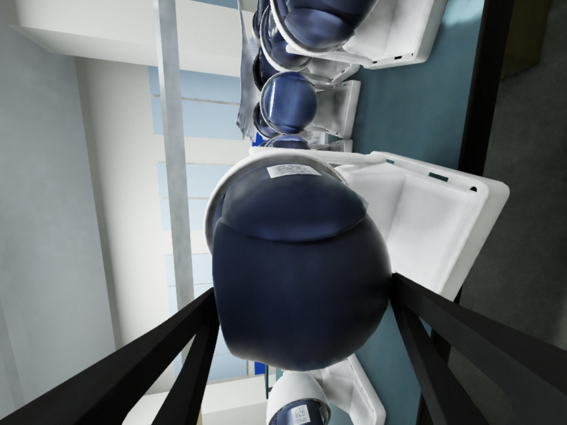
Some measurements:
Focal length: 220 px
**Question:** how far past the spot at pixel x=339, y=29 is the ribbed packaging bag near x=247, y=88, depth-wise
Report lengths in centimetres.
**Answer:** 37.2 centimetres

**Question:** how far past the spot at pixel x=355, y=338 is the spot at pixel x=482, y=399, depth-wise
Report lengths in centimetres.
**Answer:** 78.5 centimetres

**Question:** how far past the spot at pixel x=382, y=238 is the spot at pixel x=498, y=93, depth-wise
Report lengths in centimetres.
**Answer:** 75.9 centimetres

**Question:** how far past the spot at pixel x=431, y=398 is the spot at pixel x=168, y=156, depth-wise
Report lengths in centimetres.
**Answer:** 58.0 centimetres

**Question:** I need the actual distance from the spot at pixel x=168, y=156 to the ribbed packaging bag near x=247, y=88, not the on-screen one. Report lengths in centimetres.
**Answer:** 28.8 centimetres

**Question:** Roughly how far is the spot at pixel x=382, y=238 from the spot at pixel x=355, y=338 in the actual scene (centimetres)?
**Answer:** 4.6 centimetres

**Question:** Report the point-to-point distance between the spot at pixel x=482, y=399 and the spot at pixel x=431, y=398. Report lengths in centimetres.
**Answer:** 139.0 centimetres

